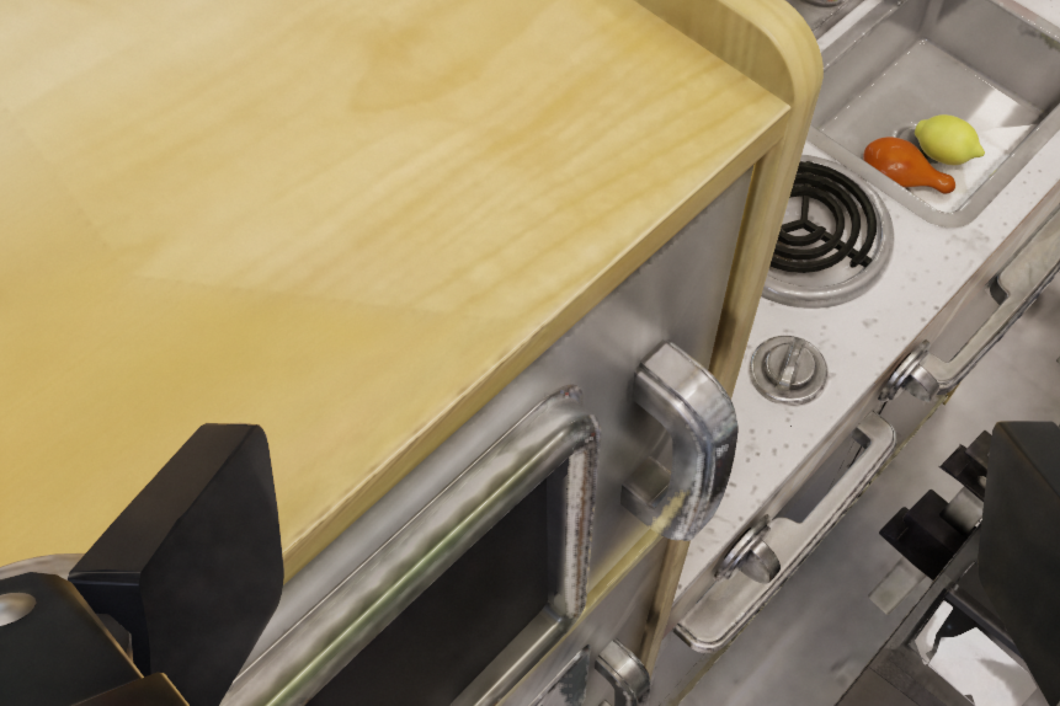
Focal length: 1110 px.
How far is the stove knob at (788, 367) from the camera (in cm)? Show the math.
Physical size ≈ 3.5 cm
Edge pixels: (768, 379), (812, 354)
Apparent size = sqrt((812 - 768)^2 + (379 - 354)^2) = 51 px
Distance from the camera = focal length * physical size / apparent size = 1110 * 3.5 / 51 = 76.2 cm
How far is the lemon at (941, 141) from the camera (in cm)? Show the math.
Physical size ≈ 4.4 cm
Edge pixels: (922, 149), (974, 130)
Apparent size = sqrt((974 - 922)^2 + (149 - 130)^2) = 55 px
Distance from the camera = focal length * physical size / apparent size = 1110 * 4.4 / 55 = 88.8 cm
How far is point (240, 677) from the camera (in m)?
0.249
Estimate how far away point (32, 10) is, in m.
0.283
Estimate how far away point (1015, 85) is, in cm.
98.4
